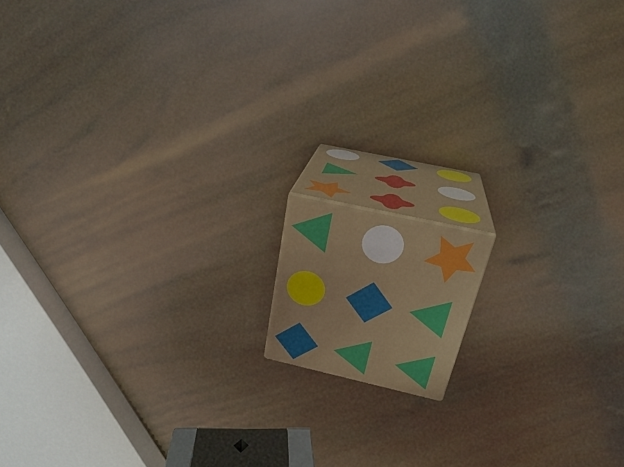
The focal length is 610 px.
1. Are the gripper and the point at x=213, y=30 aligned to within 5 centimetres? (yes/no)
no
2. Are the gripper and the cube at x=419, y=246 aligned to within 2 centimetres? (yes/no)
no
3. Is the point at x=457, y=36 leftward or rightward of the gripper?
right
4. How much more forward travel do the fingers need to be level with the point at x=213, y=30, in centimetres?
10.4 centimetres
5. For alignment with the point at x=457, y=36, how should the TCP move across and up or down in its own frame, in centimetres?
right: 6.3 centimetres, up: 8.5 centimetres
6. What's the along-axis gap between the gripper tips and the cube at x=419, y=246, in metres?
0.039 metres
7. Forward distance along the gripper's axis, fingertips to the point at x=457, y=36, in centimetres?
8.6 centimetres
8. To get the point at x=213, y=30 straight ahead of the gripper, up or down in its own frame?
up
